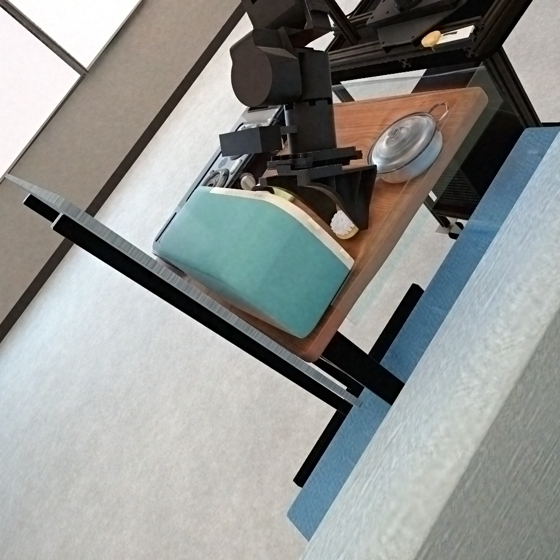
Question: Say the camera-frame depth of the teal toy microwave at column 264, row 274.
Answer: around 49.8 centimeters

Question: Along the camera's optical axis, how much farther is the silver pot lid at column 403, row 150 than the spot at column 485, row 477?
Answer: around 21.6 centimeters

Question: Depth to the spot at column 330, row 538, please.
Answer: around 32.5 centimeters

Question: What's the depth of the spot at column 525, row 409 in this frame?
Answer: around 37.9 centimeters

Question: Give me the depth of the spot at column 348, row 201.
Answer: around 57.2 centimeters

